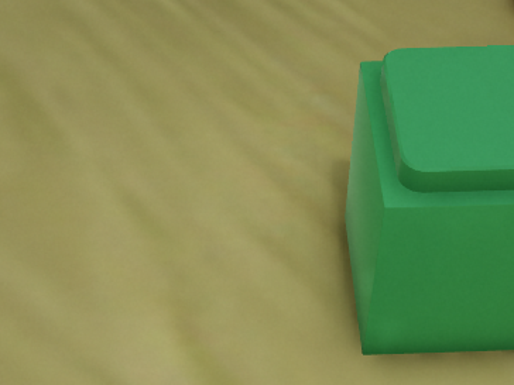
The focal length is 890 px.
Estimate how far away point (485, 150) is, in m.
0.12
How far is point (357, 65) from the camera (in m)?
0.20
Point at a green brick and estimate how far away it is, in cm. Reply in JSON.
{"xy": [510, 196], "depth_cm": 12.6}
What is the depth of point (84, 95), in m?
0.20
